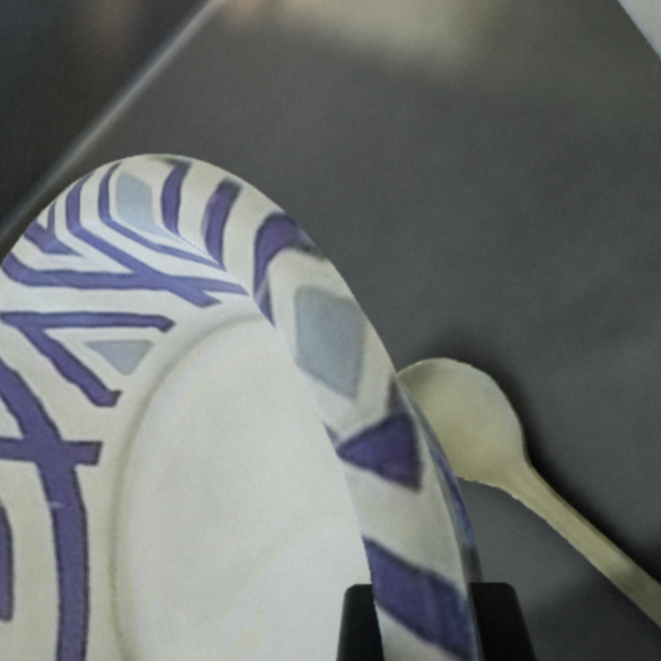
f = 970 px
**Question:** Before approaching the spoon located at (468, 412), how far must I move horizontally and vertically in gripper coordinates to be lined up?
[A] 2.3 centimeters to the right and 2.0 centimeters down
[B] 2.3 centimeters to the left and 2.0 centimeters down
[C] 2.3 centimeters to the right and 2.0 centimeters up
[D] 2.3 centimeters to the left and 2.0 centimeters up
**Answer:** A

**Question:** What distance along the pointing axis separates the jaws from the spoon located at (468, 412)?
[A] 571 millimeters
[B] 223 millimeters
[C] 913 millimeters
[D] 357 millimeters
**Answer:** B

